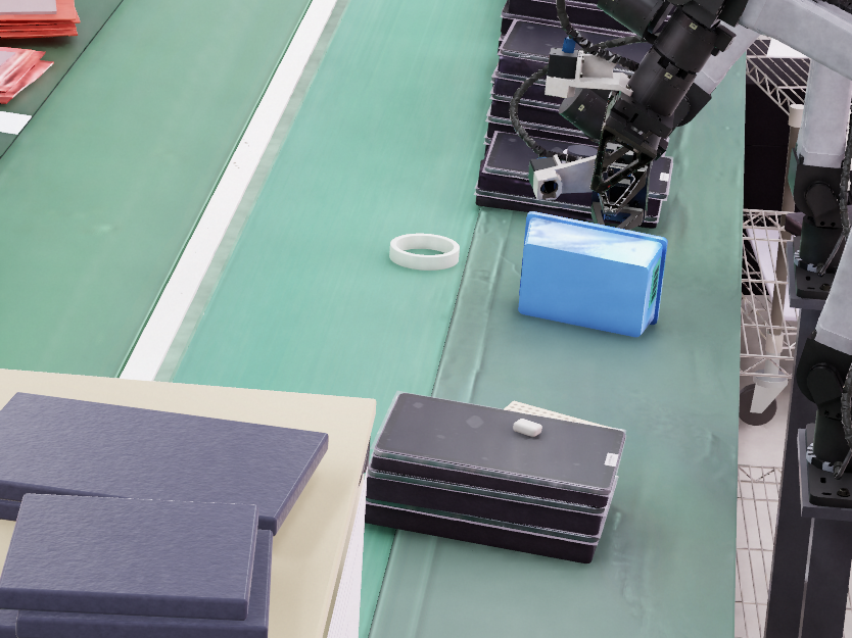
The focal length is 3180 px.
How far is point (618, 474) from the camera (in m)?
3.388
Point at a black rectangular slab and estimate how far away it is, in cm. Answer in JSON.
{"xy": [571, 444], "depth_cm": 322.6}
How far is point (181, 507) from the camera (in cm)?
215.3
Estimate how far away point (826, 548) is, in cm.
340.1
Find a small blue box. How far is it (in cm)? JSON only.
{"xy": [596, 292], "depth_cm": 374.8}
